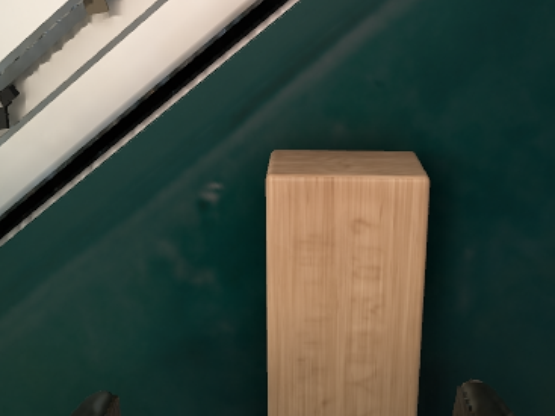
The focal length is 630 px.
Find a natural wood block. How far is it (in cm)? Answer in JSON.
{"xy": [318, 273], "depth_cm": 9.7}
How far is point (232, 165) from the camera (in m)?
0.109
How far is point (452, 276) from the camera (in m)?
0.112
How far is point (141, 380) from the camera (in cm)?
12.0
